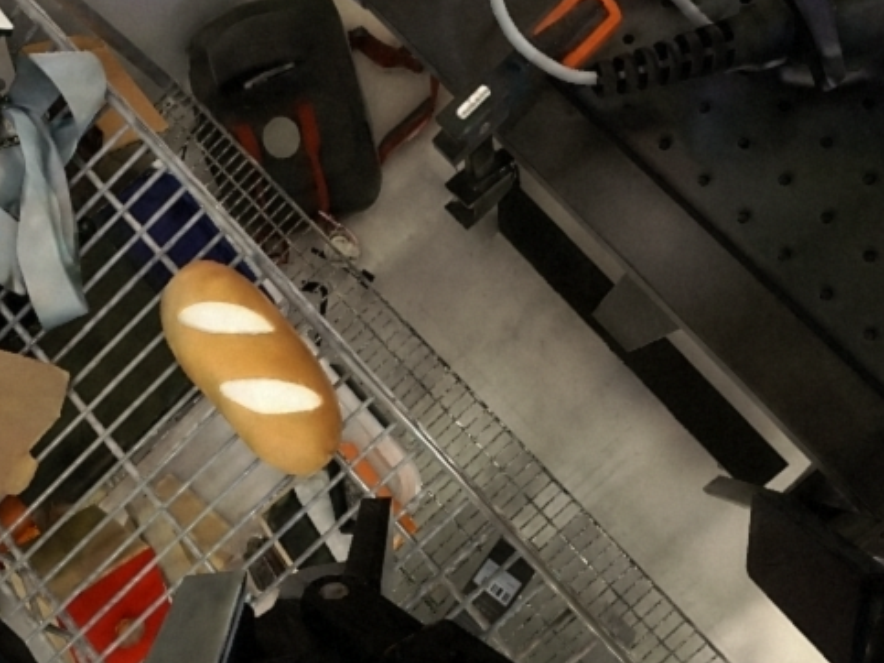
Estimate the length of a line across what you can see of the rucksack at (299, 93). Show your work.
Real span: about 39.5 cm
Opposite edges: (207, 20), (385, 161)
Span in the image = sqrt((385 - 207)^2 + (161 - 20)^2) = 227 px
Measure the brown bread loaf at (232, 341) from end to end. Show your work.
Real span: about 13.3 cm
Opposite edges: (175, 274), (330, 457)
Span in the image = sqrt((330 - 175)^2 + (457 - 274)^2) = 240 px
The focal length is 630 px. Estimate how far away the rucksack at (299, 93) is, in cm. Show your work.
Depth = focal length * real span / span in the image = 630 * 39.5 / 227 = 109.6 cm
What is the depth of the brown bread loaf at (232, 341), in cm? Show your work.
Depth = focal length * real span / span in the image = 630 * 13.3 / 240 = 34.9 cm
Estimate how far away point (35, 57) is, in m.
0.38
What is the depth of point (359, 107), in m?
1.05
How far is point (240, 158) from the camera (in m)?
1.07
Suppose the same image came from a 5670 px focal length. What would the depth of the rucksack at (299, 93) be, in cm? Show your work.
Depth = focal length * real span / span in the image = 5670 * 39.5 / 227 = 986.6 cm
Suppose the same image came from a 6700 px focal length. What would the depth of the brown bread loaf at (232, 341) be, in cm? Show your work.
Depth = focal length * real span / span in the image = 6700 * 13.3 / 240 = 371.3 cm
